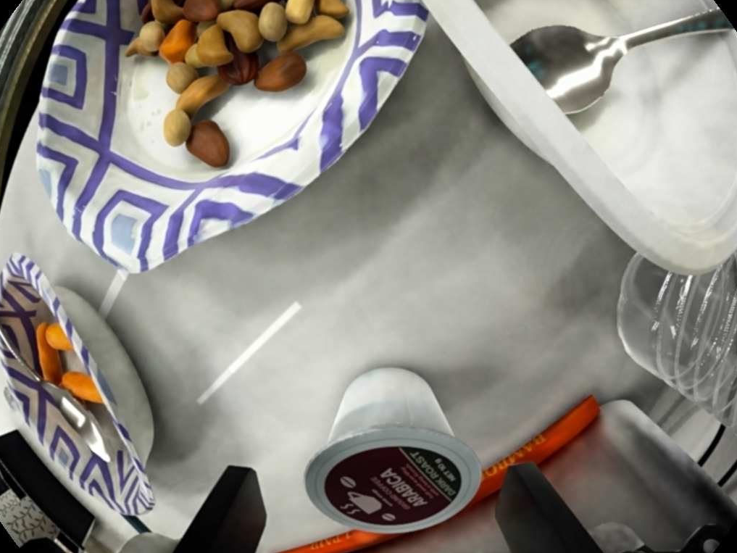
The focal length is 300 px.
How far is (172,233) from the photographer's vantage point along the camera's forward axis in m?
0.064

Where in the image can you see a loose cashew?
(333,30)

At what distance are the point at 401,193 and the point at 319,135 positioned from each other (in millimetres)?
43

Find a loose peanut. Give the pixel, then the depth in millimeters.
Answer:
(175, 117), 76 millimeters

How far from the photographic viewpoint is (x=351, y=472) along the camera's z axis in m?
0.068

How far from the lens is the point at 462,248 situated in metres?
0.100

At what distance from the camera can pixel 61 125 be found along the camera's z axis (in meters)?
0.062

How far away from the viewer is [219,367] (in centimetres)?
11.3

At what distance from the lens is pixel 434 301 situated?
10.5 cm

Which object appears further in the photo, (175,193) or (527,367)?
(527,367)

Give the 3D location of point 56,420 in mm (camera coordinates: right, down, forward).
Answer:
(-207, 96, 109)

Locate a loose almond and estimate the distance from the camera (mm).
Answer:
[290,75], 80 mm

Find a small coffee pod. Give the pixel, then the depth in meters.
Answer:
(370, 470), 0.068 meters

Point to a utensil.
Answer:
(72, 408)

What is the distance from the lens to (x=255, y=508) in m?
0.057

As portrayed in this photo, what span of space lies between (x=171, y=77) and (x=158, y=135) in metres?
0.025

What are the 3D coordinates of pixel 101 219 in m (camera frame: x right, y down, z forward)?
(-0.078, -0.016, 0.064)

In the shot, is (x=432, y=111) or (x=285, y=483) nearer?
(x=432, y=111)

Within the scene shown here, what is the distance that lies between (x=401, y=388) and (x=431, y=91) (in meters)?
0.099

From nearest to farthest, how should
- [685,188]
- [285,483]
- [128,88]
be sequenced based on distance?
[685,188]
[128,88]
[285,483]

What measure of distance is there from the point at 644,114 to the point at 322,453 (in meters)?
0.181

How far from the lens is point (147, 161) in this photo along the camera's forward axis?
9.0 centimetres
